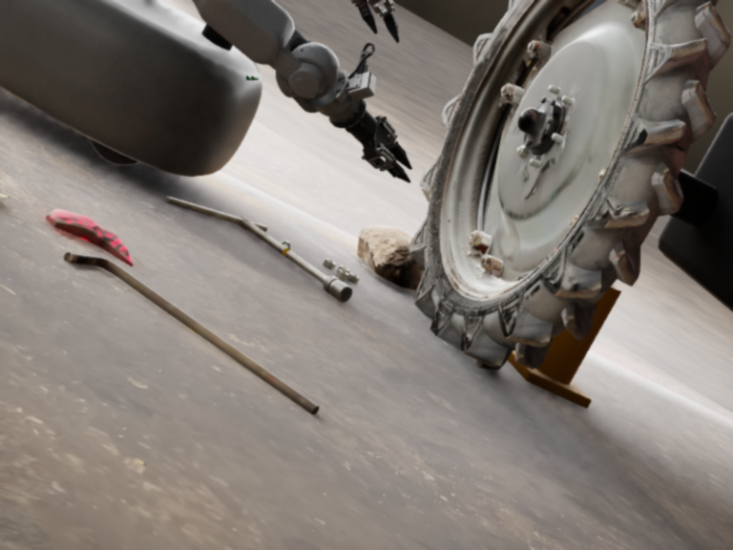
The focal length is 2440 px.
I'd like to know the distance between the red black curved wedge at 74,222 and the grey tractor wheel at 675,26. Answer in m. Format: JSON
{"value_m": 1.08}
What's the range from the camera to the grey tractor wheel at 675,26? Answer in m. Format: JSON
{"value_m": 4.04}
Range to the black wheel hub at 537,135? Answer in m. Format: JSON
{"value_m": 4.33}
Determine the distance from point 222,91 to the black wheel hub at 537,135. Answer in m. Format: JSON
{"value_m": 0.57}
